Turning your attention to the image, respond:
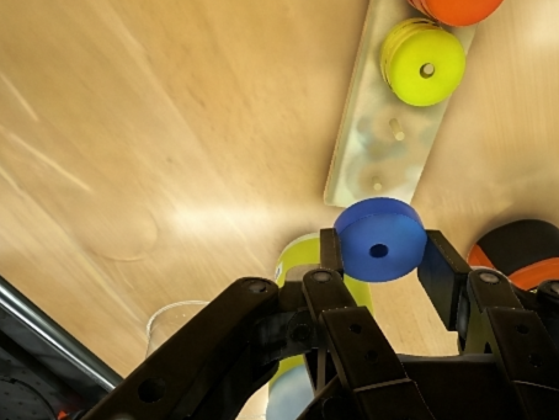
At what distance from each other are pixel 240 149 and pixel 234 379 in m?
0.184

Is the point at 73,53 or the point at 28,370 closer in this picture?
the point at 73,53

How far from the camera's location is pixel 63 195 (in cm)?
28.7

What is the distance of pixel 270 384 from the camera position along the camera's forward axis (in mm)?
221

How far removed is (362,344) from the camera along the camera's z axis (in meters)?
0.081

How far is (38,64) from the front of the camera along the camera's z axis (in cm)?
23.5

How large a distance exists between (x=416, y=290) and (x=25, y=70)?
31.4 cm

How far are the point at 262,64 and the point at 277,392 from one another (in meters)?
0.179

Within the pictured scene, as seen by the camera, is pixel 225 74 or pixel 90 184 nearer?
pixel 225 74

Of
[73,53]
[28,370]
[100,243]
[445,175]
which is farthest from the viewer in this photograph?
[28,370]

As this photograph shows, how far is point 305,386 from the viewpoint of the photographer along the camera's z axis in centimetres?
19.6

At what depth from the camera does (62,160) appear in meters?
0.271

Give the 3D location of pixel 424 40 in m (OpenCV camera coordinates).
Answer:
(0.068, -0.079, 0.173)

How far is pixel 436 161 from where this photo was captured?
0.840ft

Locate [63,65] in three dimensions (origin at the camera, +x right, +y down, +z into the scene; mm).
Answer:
(-122, -83, 234)

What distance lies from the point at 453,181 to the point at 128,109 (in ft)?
0.717

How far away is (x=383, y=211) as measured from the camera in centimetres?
14.0
